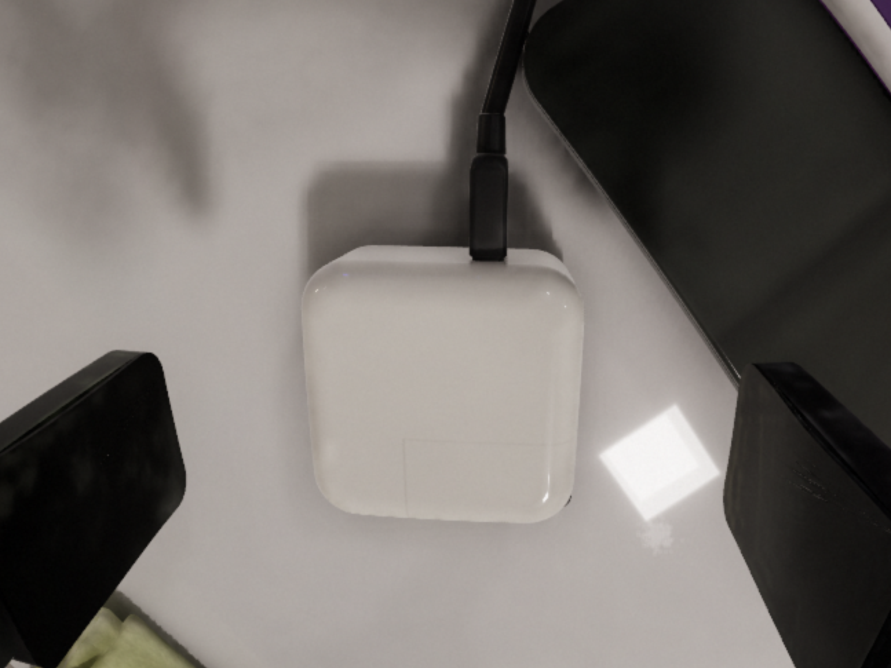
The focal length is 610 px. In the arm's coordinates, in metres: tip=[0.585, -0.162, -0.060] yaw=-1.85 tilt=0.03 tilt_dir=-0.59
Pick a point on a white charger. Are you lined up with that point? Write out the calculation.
White charger: at (445, 418)
Where the gripper would land: (451, 370)
Error right in the image ≈ -0.002 m
Error up in the image ≈ -0.008 m
Image right, in the arm's axes = (cos(yaw), sin(yaw)) = (cos(-1.85), sin(-1.85)) = (-0.276, -0.961)
Image up, in the arm's axes = (-sin(yaw), cos(yaw)) = (0.961, -0.276)
Move = error right × image right + error up × image up = -0.002 × (-0.276, -0.961) + (-0.008) × (0.961, -0.276) = (-0.007, 0.004) m
Goal = tip + move = (0.585, -0.162) + (-0.007, 0.004) = (0.578, -0.158) m
Distance to move = √((-0.007)² + 0.004²) = 0.008 m
Lined up (within 0.02 m)? 0.008 < 0.02, so yes
